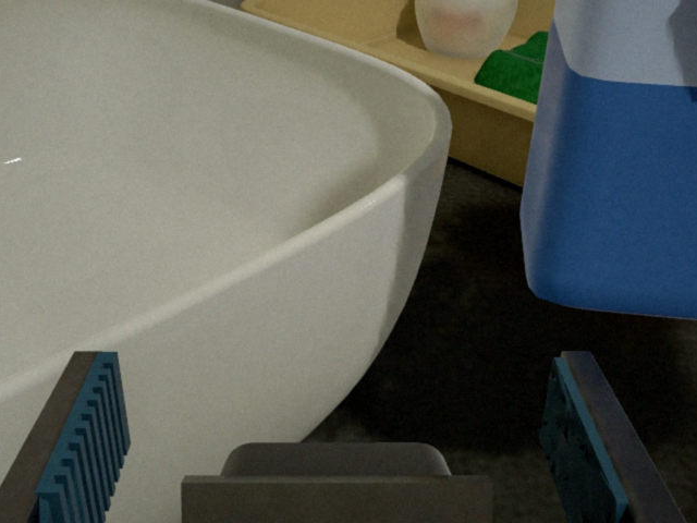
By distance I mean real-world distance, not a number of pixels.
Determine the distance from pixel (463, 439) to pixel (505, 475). 2.5 centimeters
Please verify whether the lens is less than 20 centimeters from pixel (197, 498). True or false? True
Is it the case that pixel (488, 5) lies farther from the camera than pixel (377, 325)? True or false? True
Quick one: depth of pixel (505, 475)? 33.9 centimeters
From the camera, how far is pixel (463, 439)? 35.6 centimeters
